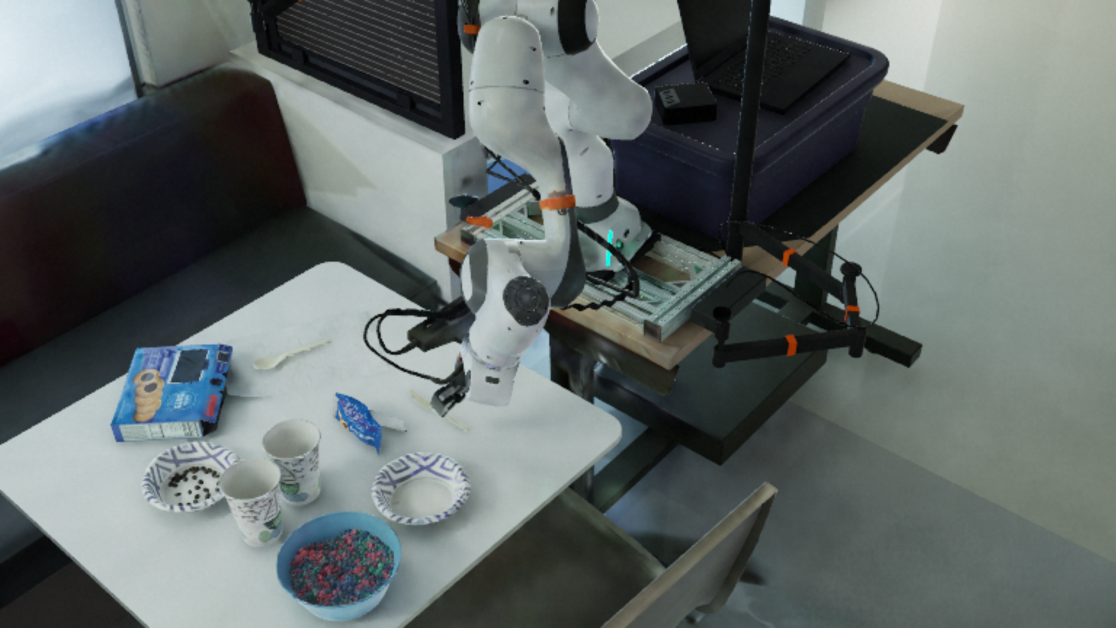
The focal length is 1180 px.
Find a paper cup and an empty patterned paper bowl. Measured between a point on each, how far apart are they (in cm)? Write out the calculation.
Paper cup: pixel (284, 448), depth ≈ 183.4 cm
Empty patterned paper bowl: pixel (416, 487), depth ≈ 185.6 cm
Difference across the image ≈ 21.3 cm
Depth difference = 185.6 − 183.4 = 2.2 cm
Total distance = √(difference across the image² + depth difference²) = √(21.3² + 2.2²) = 21.4 cm
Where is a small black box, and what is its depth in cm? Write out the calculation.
Pixel: (676, 101)
Edge pixels: (655, 106), (716, 101)
Size in pixels = √((716 − 655)² + (106 − 101)²) = 61 px
True size ≈ 12.3 cm
Distance = focal length × true size ÷ size in pixels = 1180 × 12.3 ÷ 61 = 237.9 cm
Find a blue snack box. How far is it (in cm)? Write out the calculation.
Pixel: (176, 404)
Edge pixels: (120, 395), (226, 389)
Size in pixels = √((226 − 120)² + (395 − 389)²) = 106 px
True size ≈ 17.1 cm
Distance = focal length × true size ÷ size in pixels = 1180 × 17.1 ÷ 106 = 190.4 cm
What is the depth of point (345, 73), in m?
2.727
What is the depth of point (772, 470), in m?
2.929
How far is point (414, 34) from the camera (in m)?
2.492
